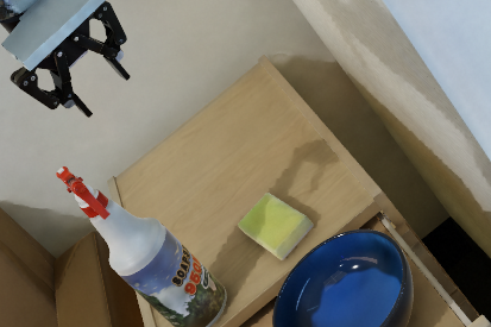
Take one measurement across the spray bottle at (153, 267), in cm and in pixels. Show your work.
Physical span: about 8.4 cm
Edges: (133, 288), (180, 242)
Span in the image = sqrt((180 - 133)^2 + (288 - 242)^2) = 66 px
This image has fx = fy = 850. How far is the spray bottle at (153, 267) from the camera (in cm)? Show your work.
Distance = focal length * physical span / span in the image = 850 * 8.4 / 66 = 108.2 cm
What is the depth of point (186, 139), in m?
1.59
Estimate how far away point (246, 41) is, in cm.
164.7
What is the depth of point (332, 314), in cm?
107.5
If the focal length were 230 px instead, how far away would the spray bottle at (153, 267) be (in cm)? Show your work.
Distance = focal length * physical span / span in the image = 230 * 8.4 / 66 = 29.3 cm
